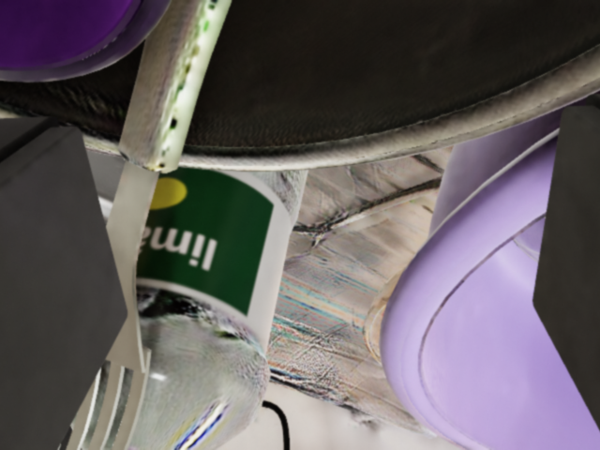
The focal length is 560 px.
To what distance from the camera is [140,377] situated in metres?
0.12

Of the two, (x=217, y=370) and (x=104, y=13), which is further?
(x=217, y=370)

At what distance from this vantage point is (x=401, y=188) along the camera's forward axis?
356mm

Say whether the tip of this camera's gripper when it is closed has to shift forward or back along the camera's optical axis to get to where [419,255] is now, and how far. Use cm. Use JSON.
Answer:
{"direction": "forward", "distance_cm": 7.0}

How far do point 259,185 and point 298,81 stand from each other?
6.0cm

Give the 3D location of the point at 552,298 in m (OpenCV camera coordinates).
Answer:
(0.030, 0.009, 0.065)

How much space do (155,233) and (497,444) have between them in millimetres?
196

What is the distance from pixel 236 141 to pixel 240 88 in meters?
0.02

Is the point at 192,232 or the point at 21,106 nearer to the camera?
the point at 21,106

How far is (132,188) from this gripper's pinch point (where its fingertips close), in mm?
61

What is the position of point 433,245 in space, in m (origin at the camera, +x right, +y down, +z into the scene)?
(0.032, 0.005, 0.132)

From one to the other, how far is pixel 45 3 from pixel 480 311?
9.16 inches

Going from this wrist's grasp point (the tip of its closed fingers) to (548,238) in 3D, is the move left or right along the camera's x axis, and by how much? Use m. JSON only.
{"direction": "right", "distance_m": 0.027}

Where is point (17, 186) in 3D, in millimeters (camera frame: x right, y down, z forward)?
(-25, -4, 51)

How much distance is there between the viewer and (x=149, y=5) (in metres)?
0.09

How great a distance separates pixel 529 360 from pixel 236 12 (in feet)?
0.79

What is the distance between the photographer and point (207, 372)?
5.62 inches

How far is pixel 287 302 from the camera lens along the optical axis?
1.564 ft

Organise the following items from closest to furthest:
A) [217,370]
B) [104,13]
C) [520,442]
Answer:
[104,13]
[217,370]
[520,442]

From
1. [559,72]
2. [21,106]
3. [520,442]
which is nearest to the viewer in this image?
[559,72]

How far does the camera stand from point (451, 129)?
0.10 meters

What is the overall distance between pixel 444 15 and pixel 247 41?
0.158 ft

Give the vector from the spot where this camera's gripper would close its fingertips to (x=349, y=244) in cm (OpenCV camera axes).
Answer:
(3.4, 1.5, 34.6)

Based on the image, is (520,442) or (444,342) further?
(520,442)

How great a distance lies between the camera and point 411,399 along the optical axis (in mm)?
212

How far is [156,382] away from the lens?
139 millimetres

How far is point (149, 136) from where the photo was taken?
0.11 meters
